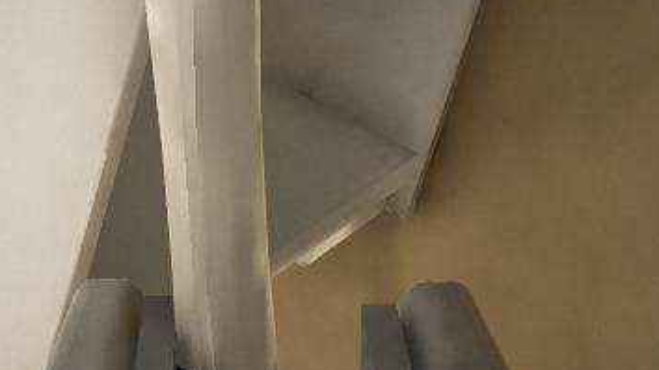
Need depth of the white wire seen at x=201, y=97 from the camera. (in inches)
Looks like 3.2 inches.

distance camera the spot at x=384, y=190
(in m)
Around 0.241 metres.

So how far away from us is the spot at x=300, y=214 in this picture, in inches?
About 8.6 inches from the camera.

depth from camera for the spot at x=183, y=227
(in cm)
8.4 centimetres from the camera.

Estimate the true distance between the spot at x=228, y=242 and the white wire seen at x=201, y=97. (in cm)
I get 0.8 centimetres.

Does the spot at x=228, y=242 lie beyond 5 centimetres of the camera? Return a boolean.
True

